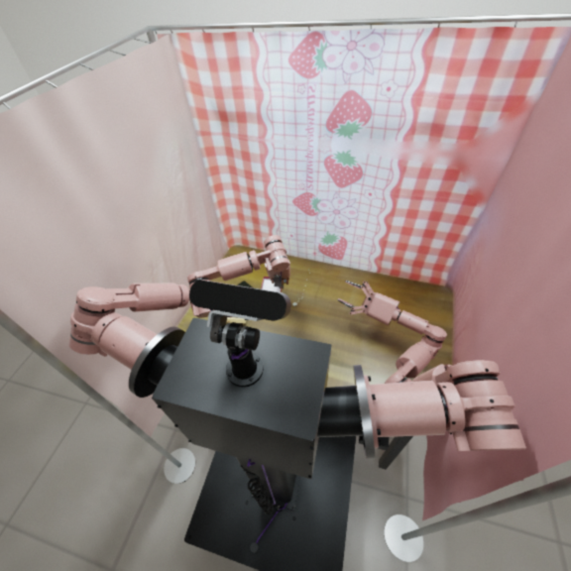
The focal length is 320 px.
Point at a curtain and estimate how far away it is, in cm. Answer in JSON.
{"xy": [436, 140], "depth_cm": 95.1}
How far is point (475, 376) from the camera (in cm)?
57.1
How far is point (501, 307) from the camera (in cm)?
85.6
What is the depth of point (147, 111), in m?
0.947
